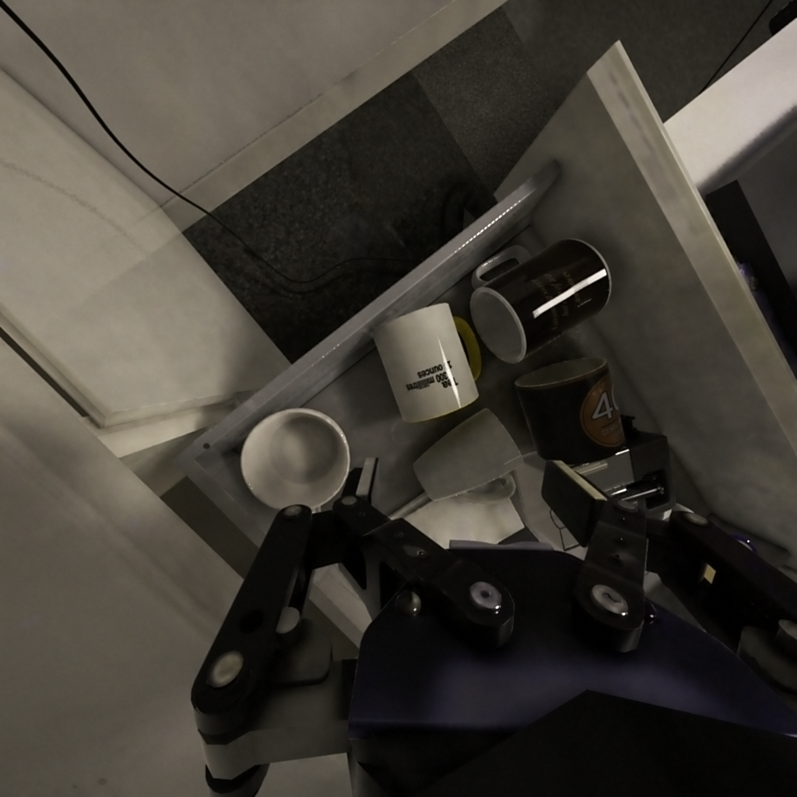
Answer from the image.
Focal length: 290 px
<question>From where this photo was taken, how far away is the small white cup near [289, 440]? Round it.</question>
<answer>32 centimeters</answer>
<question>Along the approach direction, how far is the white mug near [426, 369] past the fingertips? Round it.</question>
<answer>11 centimeters</answer>
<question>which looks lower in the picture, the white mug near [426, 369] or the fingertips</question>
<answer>the fingertips</answer>
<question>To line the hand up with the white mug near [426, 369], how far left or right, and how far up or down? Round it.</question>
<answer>1 centimeter left, 4 centimeters up</answer>
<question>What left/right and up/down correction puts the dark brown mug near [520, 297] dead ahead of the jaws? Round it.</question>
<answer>7 centimeters right, 10 centimeters up</answer>
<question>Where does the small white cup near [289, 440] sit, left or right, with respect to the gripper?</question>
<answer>left</answer>
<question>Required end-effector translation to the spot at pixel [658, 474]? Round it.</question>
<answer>25 centimeters right, 8 centimeters down, 15 centimeters forward</answer>
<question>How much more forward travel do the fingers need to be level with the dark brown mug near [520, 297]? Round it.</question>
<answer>13 centimeters</answer>
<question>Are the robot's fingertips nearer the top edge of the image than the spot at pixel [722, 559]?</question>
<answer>yes</answer>
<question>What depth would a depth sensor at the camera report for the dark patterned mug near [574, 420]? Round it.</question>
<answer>28 centimeters</answer>
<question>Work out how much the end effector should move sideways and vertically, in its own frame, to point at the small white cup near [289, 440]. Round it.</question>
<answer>15 centimeters left, 5 centimeters down</answer>
